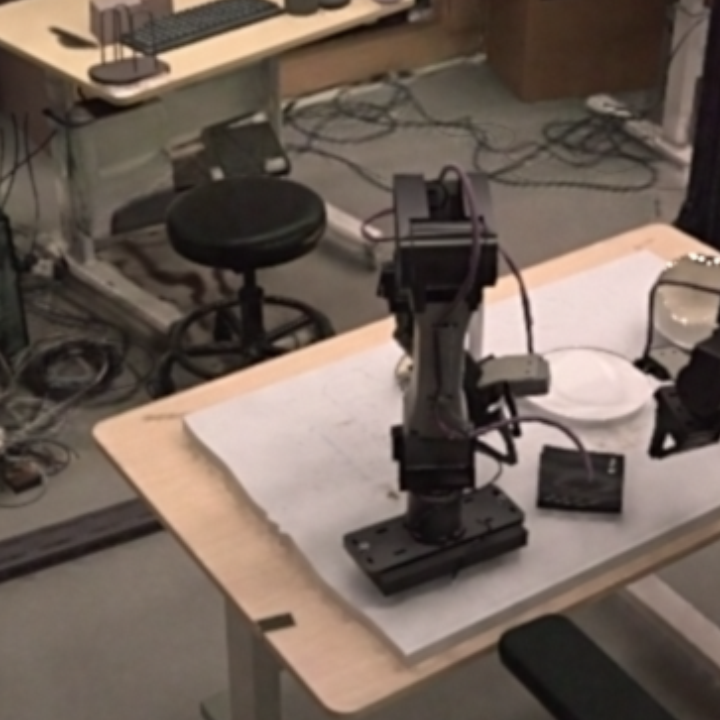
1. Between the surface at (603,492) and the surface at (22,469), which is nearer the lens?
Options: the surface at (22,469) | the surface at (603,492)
the surface at (603,492)
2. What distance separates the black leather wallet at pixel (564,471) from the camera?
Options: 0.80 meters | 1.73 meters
1.73 meters
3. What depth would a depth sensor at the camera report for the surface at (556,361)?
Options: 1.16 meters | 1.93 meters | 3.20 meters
1.93 meters
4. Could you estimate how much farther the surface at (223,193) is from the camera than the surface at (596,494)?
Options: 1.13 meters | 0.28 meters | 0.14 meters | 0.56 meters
1.13 meters
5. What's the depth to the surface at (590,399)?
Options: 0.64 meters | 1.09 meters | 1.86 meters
1.86 meters
